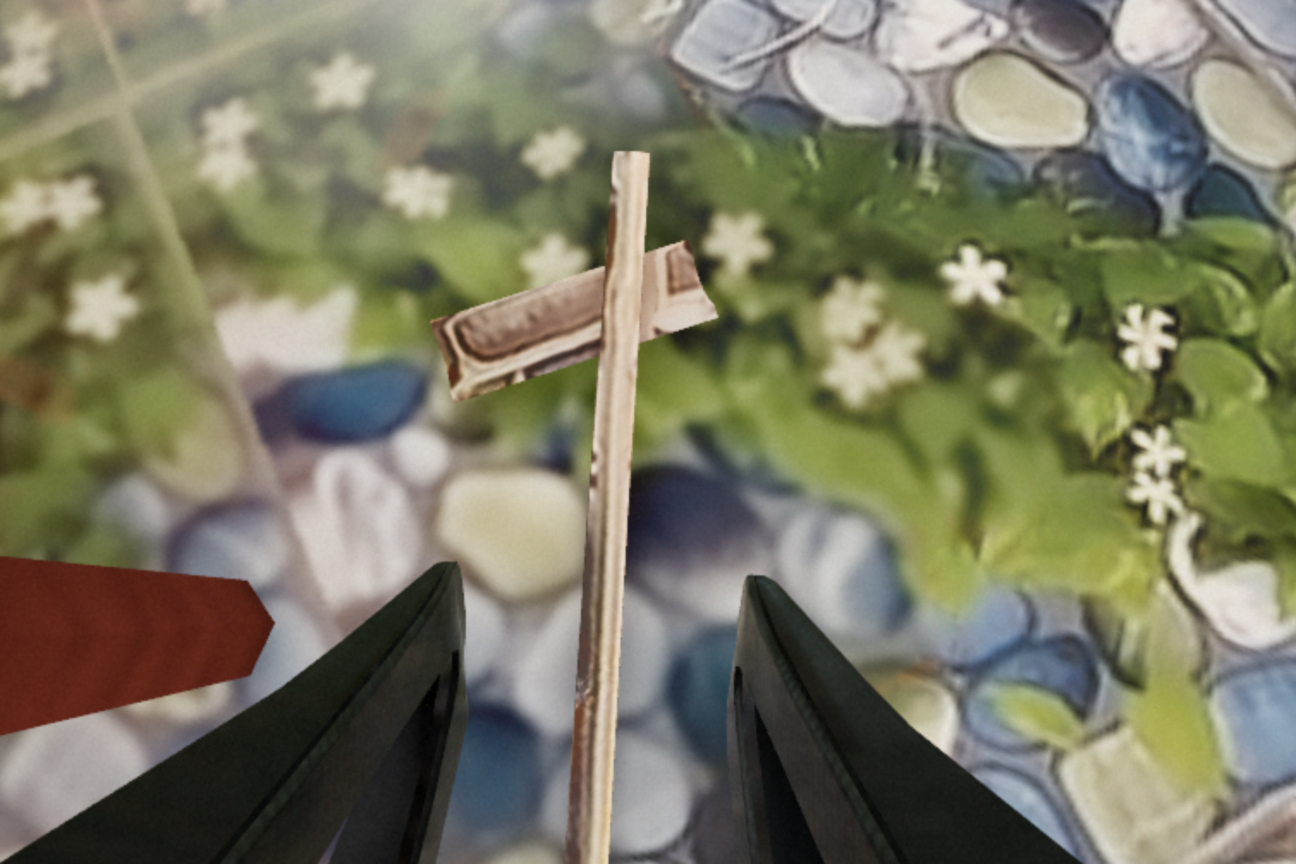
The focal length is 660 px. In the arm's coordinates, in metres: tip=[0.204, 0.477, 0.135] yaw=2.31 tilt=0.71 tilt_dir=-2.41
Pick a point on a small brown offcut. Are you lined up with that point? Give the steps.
Small brown offcut: at (519, 332)
Going straight down, the gripper lands at: (602, 574)
Gap right in the image ≈ -0.031 m
Gap up in the image ≈ 0.080 m
Image right, in the arm's axes = (cos(yaw), sin(yaw)) = (cos(2.31), sin(2.31)) = (-0.674, 0.739)
Image up, in the arm's axes = (-sin(yaw), cos(yaw)) = (-0.739, -0.674)
Move = gap right · image right + gap up · image up = -0.031 · (-0.674, 0.739) + 0.080 · (-0.739, -0.674) = (-0.038, -0.077) m
Target = tip + move = (0.204, 0.477) + (-0.038, -0.077) = (0.166, 0.400) m
Length of the move = √((-0.038)² + (-0.077)²) = 0.086 m
Lined up (within 0.02 m)? 0.086 ≥ 0.02, so no
